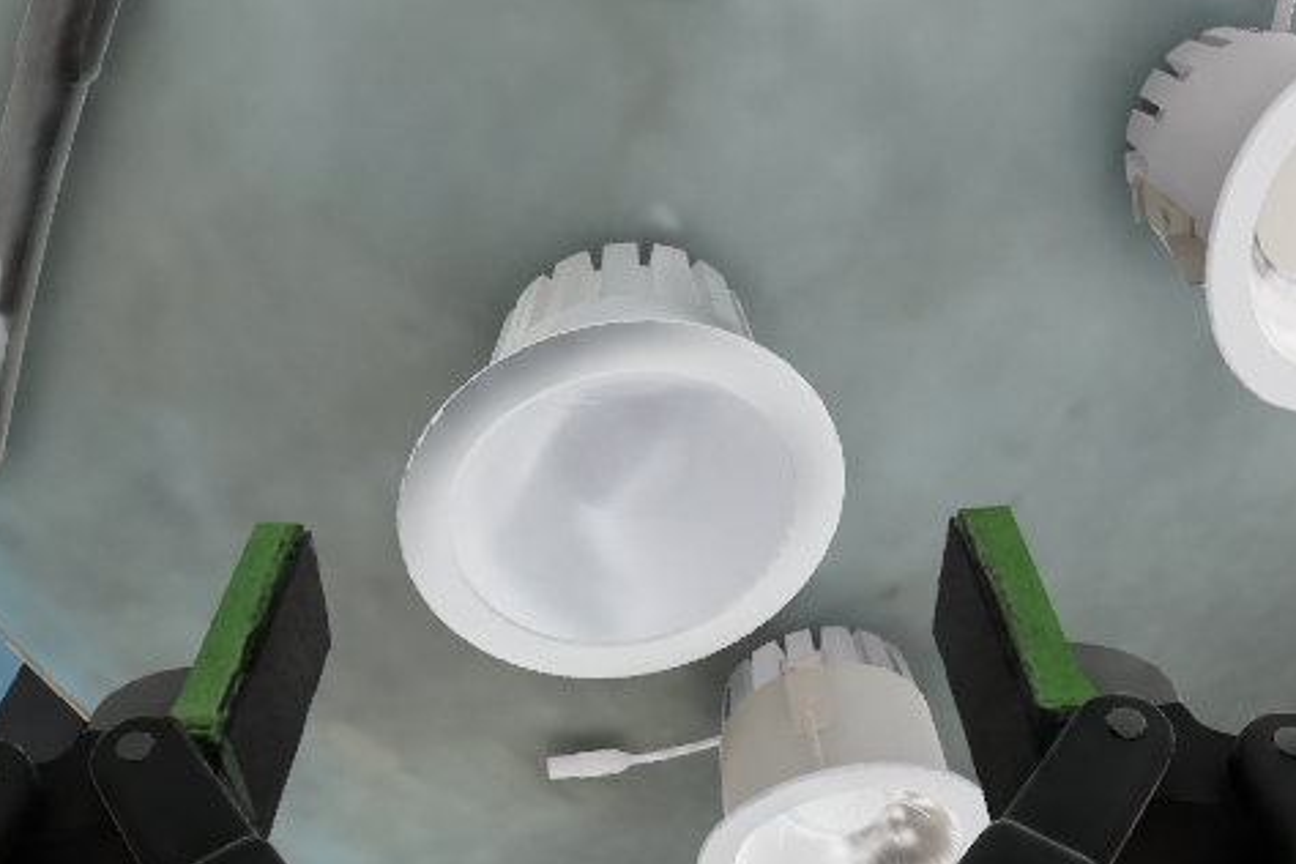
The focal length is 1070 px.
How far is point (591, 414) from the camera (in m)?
0.17
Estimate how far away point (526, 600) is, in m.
0.17
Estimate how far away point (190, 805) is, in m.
0.09
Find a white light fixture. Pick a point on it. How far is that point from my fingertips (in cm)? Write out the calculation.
Where the fingertips would meet: pixel (630, 526), depth ≈ 15.6 cm
White light fixture: pixel (684, 479), depth ≈ 17.8 cm
Forward = object depth - fingertip depth = 17.8 - 15.6 = 2.2 cm
Right of the fingertips ≈ 0.9 cm
Down from the fingertips ≈ -0.4 cm
Straight-line distance = sqrt(forward^2 + right^2 + down^2) = sqrt(2.2^2 + 0.9^2 + (-0.4)^2) = 2.4 cm
